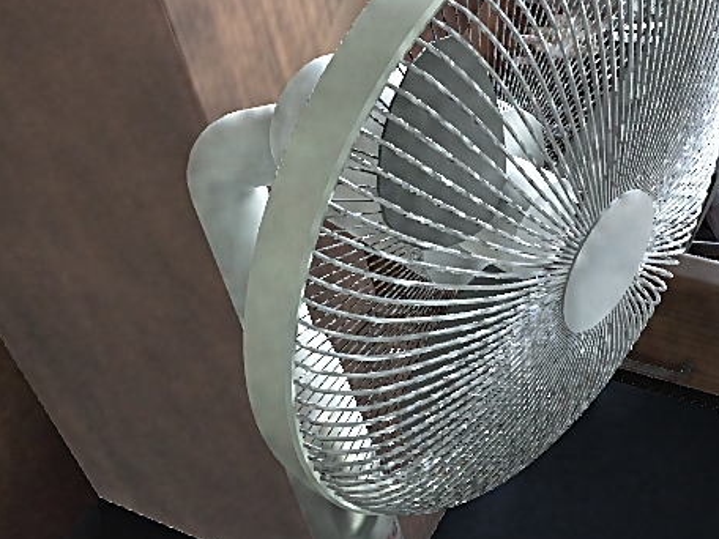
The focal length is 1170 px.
**what's the gap in depth from the point at (x=407, y=164) to the point at (x=131, y=489)
Measure in meters.**
1.02m

**Tell me the distance from the viewpoint to the point at (x=584, y=342). Measure in meters.**
0.50m

**Does the point at (x=13, y=424) fall at a range of less than 3m from the camera?**
Yes

